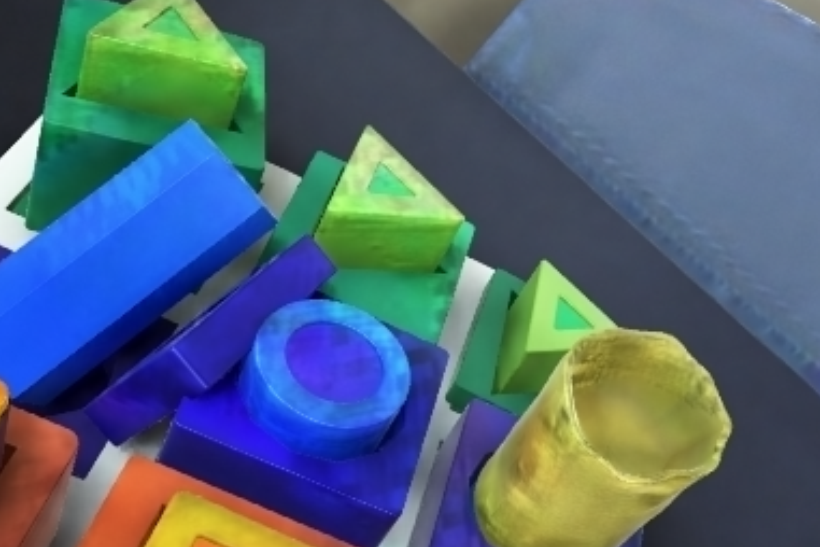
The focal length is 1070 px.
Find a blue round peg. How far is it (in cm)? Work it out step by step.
Location: (338, 380)
Endpoints: (254, 343), (395, 414)
Size in pixels = sqrt((395 - 254)^2 + (414 - 343)^2) = 158 px
Actual size ≈ 3.6 cm
Distance = focal length * actual size / size in pixels = 1070 * 3.6 / 158 = 24.4 cm
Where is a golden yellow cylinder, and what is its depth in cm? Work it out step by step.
Location: (586, 427)
Endpoints: (537, 396), (656, 515)
Size in pixels = sqrt((656 - 537)^2 + (515 - 396)^2) = 168 px
Actual size ≈ 3.9 cm
Distance = focal length * actual size / size in pixels = 1070 * 3.9 / 168 = 24.8 cm
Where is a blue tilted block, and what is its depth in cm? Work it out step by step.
Location: (181, 231)
Endpoints: (64, 215), (149, 324)
Size in pixels = sqrt((149 - 64)^2 + (324 - 215)^2) = 138 px
Actual size ≈ 3.3 cm
Distance = focal length * actual size / size in pixels = 1070 * 3.3 / 138 = 25.6 cm
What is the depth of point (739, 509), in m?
0.369
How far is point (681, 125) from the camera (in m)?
0.503
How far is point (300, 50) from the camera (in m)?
0.424
